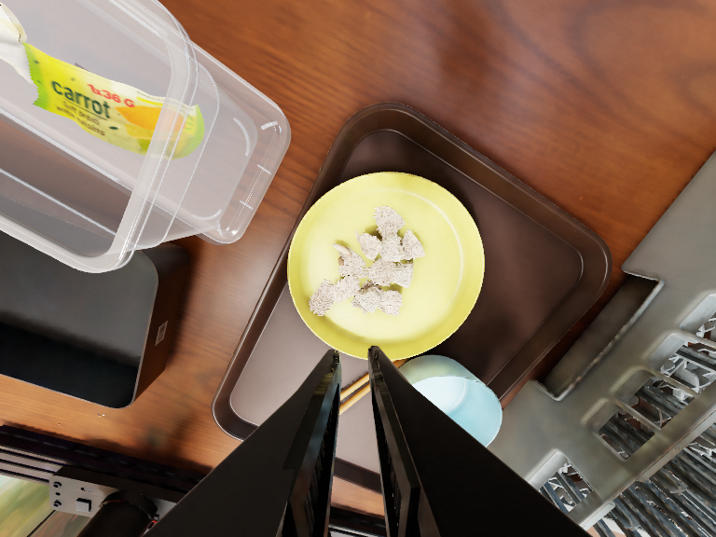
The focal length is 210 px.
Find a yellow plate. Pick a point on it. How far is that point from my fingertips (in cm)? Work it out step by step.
Where the fingertips would meet: at (356, 358), depth ≈ 9.2 cm
Yellow plate: at (427, 310), depth ≈ 22.6 cm
Forward = object depth − fingertip depth = 22.6 − 9.2 = 13.4 cm
Right of the fingertips ≈ 7.6 cm
Down from the fingertips ≈ 0.7 cm
Total distance = √(forward² + right² + down²) = √(13.4² + 7.6² + 0.7²) = 15.4 cm
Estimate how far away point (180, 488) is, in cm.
28.6
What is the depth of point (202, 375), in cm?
25.9
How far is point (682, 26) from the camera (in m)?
0.168
